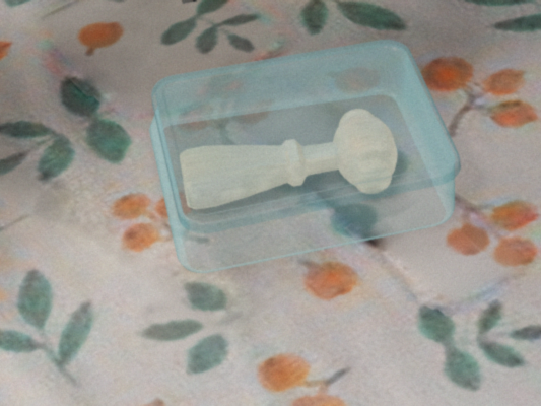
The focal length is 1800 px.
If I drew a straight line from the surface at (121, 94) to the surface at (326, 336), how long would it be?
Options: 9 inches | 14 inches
9 inches

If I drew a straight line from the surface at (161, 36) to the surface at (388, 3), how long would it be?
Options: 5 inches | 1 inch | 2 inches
5 inches

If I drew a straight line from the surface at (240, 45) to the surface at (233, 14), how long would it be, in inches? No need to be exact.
1 inch

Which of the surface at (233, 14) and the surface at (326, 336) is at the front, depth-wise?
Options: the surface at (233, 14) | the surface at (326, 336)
the surface at (326, 336)

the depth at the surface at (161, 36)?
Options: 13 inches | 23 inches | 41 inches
41 inches

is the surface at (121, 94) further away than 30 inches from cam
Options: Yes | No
Yes

